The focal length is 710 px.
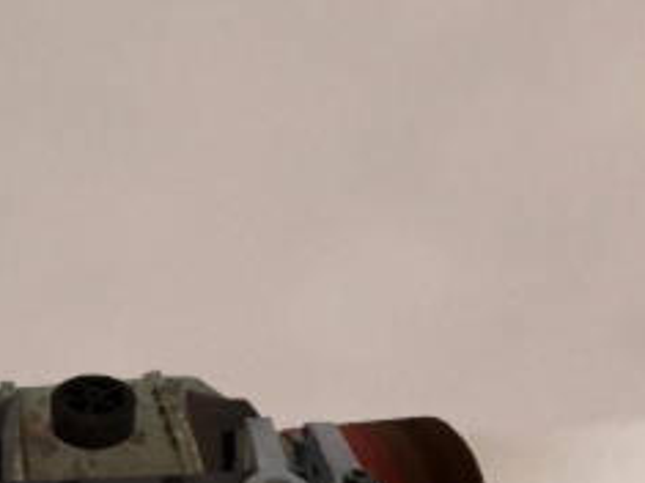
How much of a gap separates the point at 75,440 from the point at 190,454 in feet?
0.171

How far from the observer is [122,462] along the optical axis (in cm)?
29.8

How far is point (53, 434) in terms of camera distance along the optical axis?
0.304 m

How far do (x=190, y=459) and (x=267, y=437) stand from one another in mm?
177

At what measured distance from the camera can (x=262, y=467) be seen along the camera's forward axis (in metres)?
0.128

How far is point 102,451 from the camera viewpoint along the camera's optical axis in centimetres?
30.2

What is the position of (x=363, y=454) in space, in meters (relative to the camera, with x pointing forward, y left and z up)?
(0.376, -0.020, -0.113)

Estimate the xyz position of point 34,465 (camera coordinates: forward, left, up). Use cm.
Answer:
(28.3, 12.3, -10.1)

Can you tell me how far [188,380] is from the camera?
376 mm

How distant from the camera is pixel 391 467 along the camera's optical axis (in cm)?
37.5

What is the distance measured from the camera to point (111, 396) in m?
0.319

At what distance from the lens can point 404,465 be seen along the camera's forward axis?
1.242 feet
